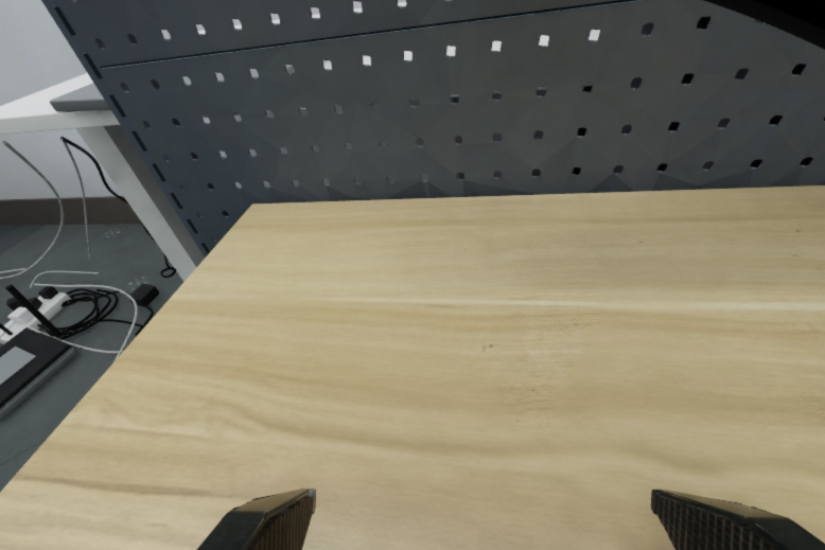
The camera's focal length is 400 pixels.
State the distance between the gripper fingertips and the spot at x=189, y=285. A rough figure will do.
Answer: about 22 cm
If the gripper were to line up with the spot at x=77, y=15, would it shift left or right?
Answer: left
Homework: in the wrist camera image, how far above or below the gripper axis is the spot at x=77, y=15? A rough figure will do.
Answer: 21 cm up
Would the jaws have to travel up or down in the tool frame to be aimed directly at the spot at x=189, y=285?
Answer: up
